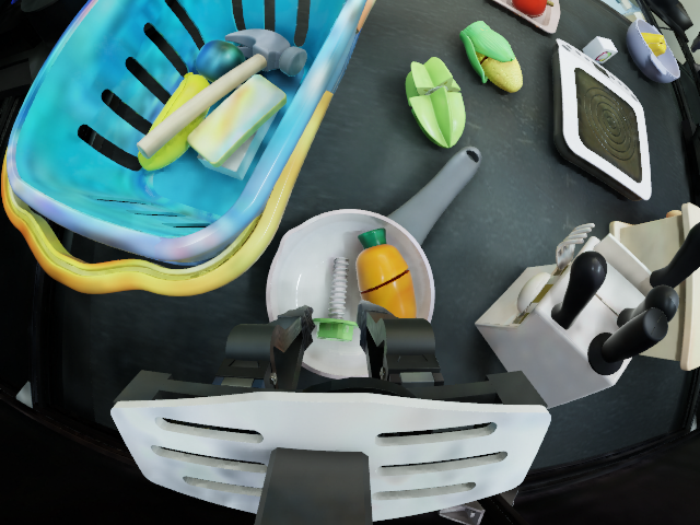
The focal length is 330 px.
<question>How far does the camera sit from the green toy screw near (334, 328), in cm?</question>
<answer>Approximately 21.4cm.</answer>
<question>The green toy screw near (334, 328) and the green toy star fruit near (435, 125): distance, in cm?</question>
<answer>Roughly 17.7cm in a straight line.</answer>
<question>Straight-line distance, point (633, 112) to the blue basket near (36, 144), in cm?</question>
<answer>Roughly 57.3cm in a straight line.</answer>
<question>In terms of depth, which comes first from the camera: the green toy star fruit near (435, 125) or point (398, 419)?</question>
<answer>It looks like point (398, 419) is nearer.</answer>
<question>What's the camera's distance to the white stove near (586, 96), in cm?</question>
<answer>I'd estimate 25.6cm.</answer>
<question>Depth of the white block near (601, 55) from the viewer, in cm?</question>
<answer>Looks like 28.5cm.</answer>
<question>Please estimate how far point (316, 111) lies from the white stove near (586, 96). Use cm.</question>
<answer>Roughly 31.9cm.</answer>
<question>What is the distance between the camera and the blue basket near (36, 144), in cm?</question>
<answer>That's 12.4cm.</answer>
